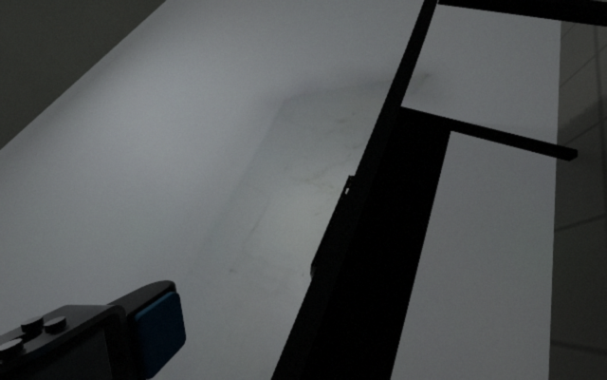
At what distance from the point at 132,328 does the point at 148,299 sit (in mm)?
10

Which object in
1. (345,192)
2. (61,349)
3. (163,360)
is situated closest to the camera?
(61,349)

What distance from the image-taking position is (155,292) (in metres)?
0.086

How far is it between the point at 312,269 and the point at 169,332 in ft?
1.494

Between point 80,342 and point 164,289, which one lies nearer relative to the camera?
point 80,342

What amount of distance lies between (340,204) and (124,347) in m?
0.514

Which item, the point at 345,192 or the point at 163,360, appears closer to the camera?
the point at 163,360

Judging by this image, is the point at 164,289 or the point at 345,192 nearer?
the point at 164,289

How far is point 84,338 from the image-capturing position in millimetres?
60

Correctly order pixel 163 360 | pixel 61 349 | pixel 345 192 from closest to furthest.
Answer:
pixel 61 349 < pixel 163 360 < pixel 345 192

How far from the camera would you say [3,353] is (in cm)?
4.9

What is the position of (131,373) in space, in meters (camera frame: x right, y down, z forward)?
(-0.053, 0.056, 0.071)

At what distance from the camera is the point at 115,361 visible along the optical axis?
0.068 m

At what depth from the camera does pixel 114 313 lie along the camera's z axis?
0.225 ft

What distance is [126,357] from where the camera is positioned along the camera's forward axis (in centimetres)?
7.0

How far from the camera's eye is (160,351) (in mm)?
78

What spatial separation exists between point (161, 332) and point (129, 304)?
0.047 feet

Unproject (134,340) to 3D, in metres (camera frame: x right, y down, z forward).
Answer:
(-0.053, 0.047, 0.072)

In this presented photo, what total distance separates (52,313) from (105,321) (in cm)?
1.4

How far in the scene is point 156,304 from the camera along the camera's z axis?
3.12 inches

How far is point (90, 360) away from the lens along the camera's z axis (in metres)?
0.061

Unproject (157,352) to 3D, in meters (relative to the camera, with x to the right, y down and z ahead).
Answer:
(-0.049, 0.054, 0.077)
